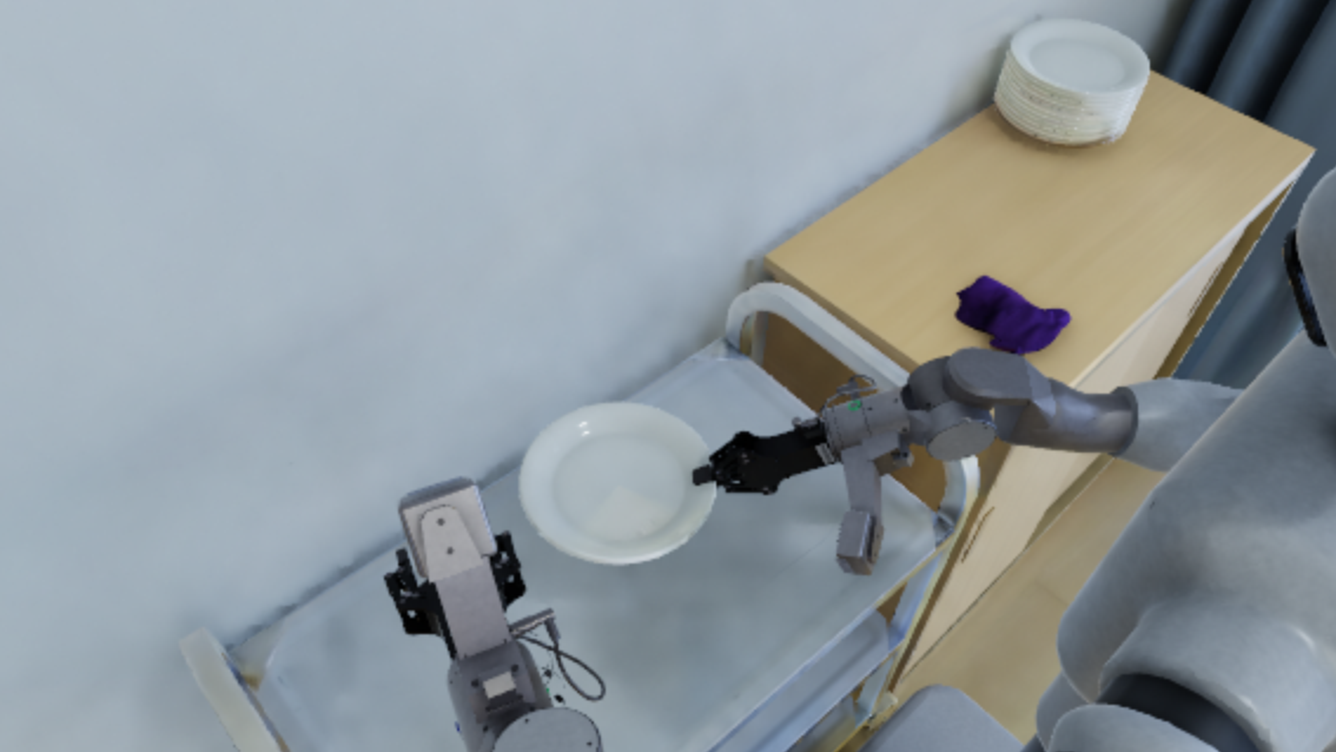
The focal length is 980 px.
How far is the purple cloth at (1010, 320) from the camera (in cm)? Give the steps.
Real size: about 13.1 cm
Endpoints: (956, 297), (1053, 339)
Apparent size = sqrt((1053 - 956)^2 + (339 - 297)^2) = 106 px
Depth = focal length * real size / apparent size = 980 * 13.1 / 106 = 121.1 cm
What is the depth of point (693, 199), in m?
1.135
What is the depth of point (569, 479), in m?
1.004
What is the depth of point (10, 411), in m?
0.699
